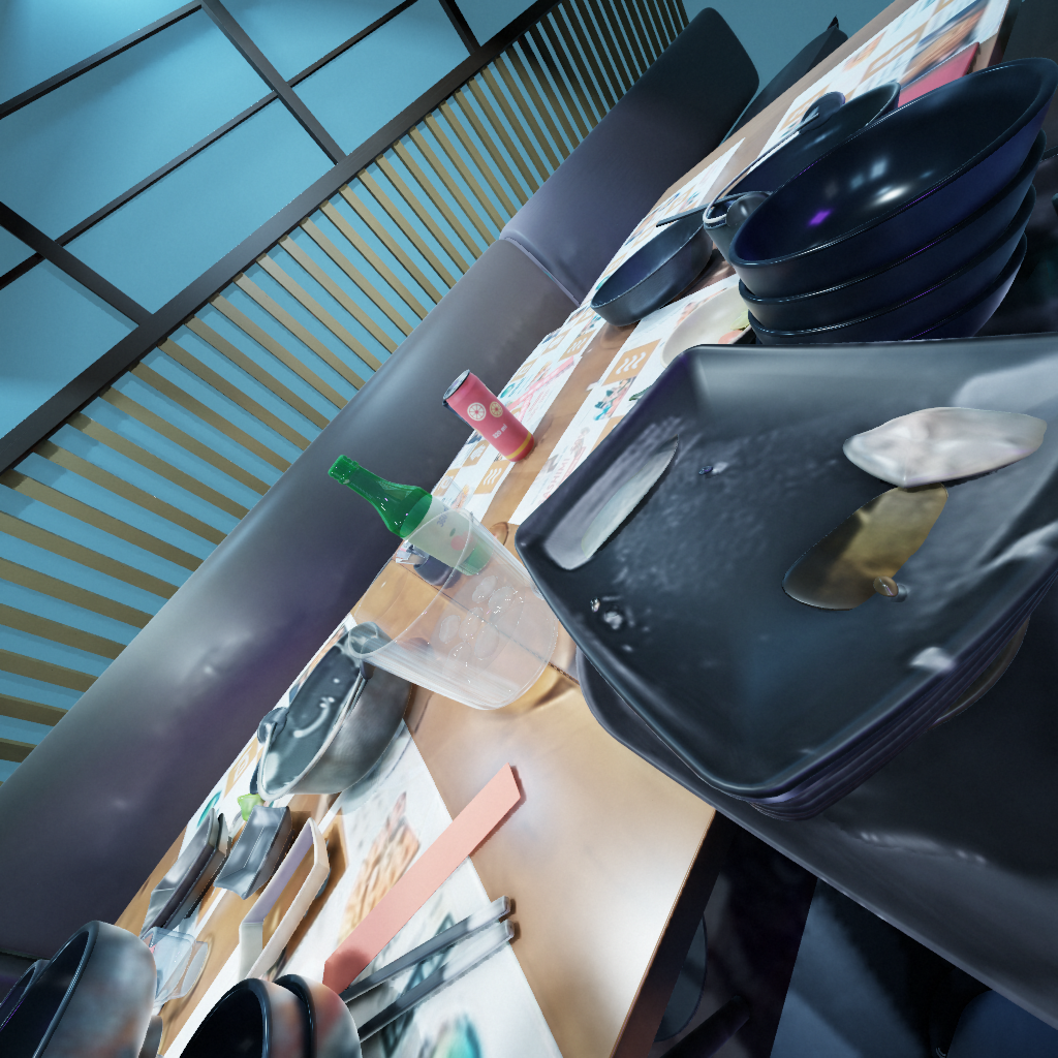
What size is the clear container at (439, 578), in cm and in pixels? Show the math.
Real size ≈ 17.0 cm
Opposite edges: (388, 561), (522, 695)
Apparent size = √((522 − 388)² + (695 − 561)²) = 190 px
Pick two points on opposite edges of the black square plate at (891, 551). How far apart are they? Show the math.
Real size ≈ 15.4 cm
Opposite edges: (616, 692), (1013, 334)
Apparent size = √((1013 − 616)² + (692 − 334)²) = 535 px
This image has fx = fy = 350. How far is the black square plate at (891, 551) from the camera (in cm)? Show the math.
Distance from the camera = focal length × real size ÷ apparent size = 350 × 15.4 ÷ 535 = 10.1 cm
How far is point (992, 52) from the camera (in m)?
0.378
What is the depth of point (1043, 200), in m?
0.238
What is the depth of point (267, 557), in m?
1.172
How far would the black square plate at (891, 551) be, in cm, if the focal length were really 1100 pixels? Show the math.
Distance from the camera = focal length × real size ÷ apparent size = 1100 × 15.4 ÷ 535 = 31.7 cm
